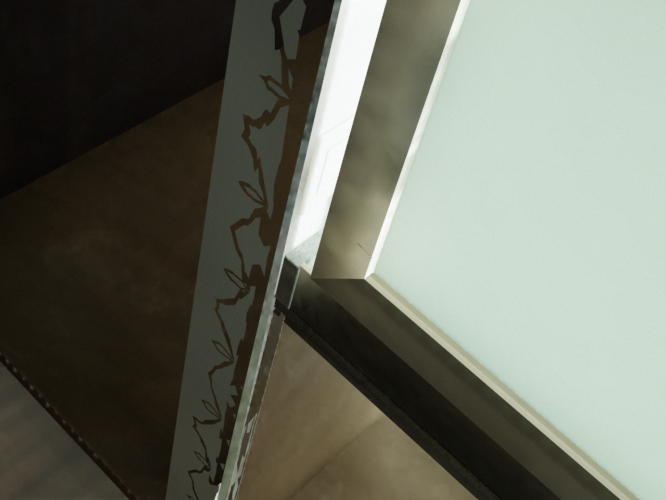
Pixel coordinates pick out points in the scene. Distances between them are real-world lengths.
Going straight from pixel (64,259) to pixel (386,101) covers 4.8 feet.
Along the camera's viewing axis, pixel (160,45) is 7.6 feet out.
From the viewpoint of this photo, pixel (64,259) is 7.1 feet away.
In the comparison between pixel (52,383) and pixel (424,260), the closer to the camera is pixel (424,260).
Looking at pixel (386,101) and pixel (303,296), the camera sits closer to pixel (386,101).
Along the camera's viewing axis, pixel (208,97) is 8.4 feet out.
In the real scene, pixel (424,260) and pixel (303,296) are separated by 0.7 feet, point to point.
